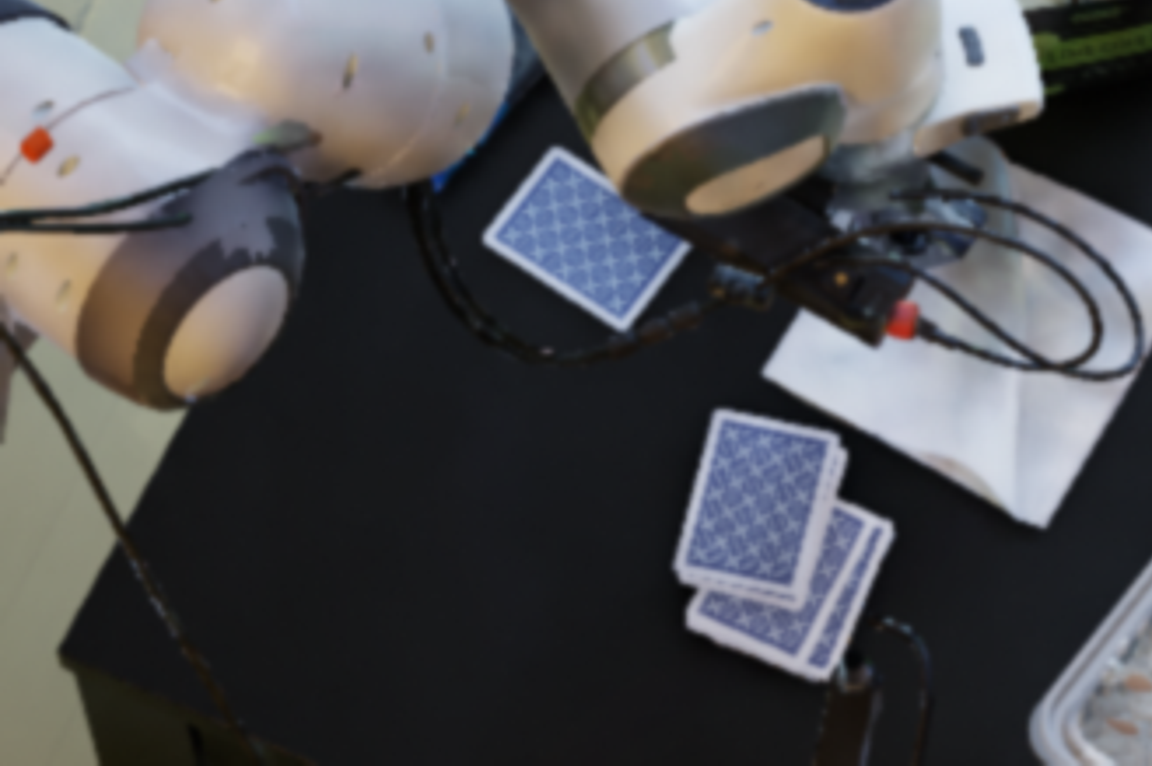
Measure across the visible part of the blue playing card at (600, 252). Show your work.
Physical size: about 8.8 cm
Edge pixels: (519, 189), (654, 293)
Size in the image = sqrt((654 - 519)^2 + (293 - 189)^2) = 170 px
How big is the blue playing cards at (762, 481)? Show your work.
Physical size: about 8.6 cm
Edge pixels: (736, 583), (777, 423)
Size in the image = sqrt((777 - 736)^2 + (583 - 423)^2) = 165 px
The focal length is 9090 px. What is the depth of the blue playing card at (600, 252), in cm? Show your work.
Depth = focal length * physical size / size in the image = 9090 * 8.8 / 170 = 470.5 cm
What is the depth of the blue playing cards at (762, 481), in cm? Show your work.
Depth = focal length * physical size / size in the image = 9090 * 8.6 / 165 = 473.8 cm
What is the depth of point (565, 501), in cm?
446.6
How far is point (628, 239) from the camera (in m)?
4.522
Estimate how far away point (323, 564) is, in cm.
445.2
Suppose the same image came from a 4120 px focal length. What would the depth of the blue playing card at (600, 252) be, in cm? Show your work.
Depth = focal length * physical size / size in the image = 4120 * 8.8 / 170 = 213.3 cm
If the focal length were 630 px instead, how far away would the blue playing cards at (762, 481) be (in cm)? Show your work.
Depth = focal length * physical size / size in the image = 630 * 8.6 / 165 = 32.8 cm
